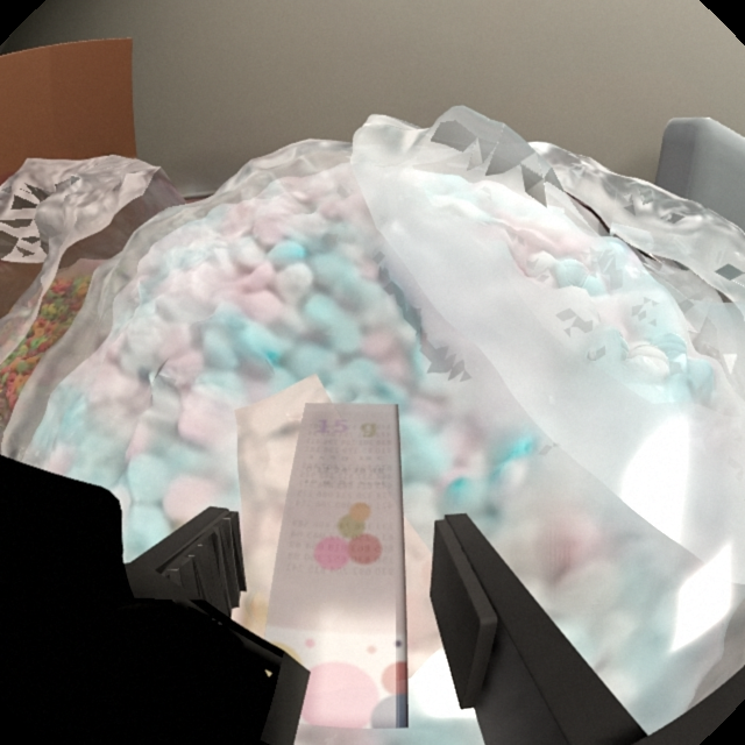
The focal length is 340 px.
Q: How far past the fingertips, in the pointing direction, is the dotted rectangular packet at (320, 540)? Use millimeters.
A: 23 millimeters.
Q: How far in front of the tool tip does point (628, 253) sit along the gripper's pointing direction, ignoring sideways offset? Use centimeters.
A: 9.7 centimeters.
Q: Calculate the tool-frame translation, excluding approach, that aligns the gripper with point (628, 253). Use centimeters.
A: Right 19.5 centimeters and up 14.2 centimeters.
